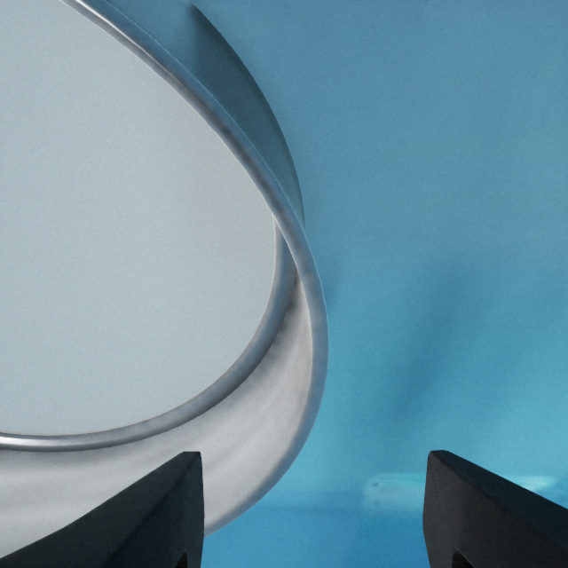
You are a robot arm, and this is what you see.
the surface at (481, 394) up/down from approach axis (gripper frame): 23 mm down.
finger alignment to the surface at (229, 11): 14 mm left; 72 mm up.
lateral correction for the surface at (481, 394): 52 mm right.
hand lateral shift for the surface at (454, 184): 32 mm right.
